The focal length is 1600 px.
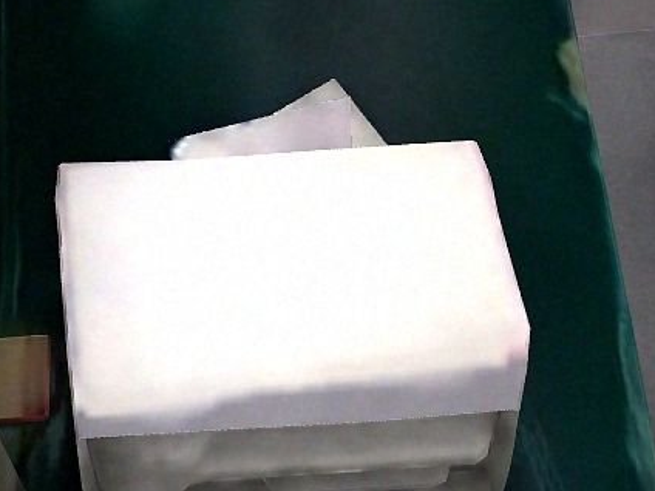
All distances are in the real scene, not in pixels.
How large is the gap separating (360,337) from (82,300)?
0.117m

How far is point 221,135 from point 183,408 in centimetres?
23.5

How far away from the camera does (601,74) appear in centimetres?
155.9

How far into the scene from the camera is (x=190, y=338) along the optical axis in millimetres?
651

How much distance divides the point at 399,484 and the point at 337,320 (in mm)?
88

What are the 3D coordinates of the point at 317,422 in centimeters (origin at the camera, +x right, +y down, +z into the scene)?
(-0.4, 7.1, 64.0)

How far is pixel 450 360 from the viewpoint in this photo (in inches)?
25.57

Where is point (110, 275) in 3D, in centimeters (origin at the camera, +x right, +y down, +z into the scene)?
(-9.1, 1.3, 67.0)

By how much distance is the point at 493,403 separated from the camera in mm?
647

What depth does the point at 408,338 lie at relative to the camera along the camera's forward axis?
65.2 cm

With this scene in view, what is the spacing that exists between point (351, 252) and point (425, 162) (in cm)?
5.9

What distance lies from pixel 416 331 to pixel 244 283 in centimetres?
7.5

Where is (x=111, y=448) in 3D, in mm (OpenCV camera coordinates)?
(-91, 86, 670)

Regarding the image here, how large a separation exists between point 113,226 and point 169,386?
0.082 metres

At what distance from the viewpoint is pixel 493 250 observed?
68.1cm

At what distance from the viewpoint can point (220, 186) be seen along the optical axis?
0.698m

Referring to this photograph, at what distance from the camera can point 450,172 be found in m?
0.704

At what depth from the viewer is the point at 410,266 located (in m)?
0.675
